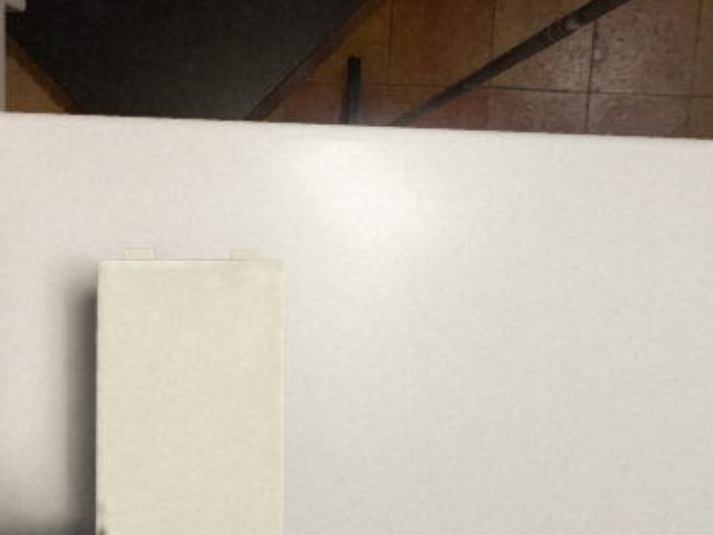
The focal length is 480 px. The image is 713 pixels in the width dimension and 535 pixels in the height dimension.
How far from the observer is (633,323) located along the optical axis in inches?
6.26

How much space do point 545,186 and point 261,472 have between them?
111 millimetres

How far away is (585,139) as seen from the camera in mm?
150

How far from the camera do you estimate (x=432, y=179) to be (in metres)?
0.14

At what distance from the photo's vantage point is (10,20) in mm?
585

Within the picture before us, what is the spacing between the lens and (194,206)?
0.12m

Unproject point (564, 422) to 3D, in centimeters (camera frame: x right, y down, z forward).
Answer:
(5.4, 4.3, 15.8)

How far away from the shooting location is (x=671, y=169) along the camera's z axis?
156 millimetres

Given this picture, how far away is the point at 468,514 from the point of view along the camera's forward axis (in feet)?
0.51

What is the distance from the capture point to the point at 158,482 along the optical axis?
7.0 cm

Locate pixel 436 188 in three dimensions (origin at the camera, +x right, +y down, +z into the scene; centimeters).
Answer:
(1.8, -2.2, 14.1)

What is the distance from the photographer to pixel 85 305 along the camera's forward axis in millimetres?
121

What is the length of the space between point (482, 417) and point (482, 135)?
0.260 feet

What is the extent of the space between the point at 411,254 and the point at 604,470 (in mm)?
85

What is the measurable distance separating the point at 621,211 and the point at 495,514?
93mm

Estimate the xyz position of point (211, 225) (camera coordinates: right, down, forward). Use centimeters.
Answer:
(-4.2, -1.2, 12.7)
